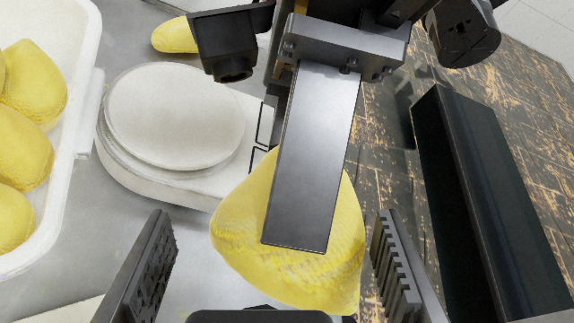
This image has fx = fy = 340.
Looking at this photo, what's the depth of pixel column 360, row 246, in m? about 0.132 m
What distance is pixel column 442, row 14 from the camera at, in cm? about 38.1 cm
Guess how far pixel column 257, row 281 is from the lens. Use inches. about 4.9 in
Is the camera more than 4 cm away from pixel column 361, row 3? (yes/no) yes
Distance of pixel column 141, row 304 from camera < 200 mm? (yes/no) yes
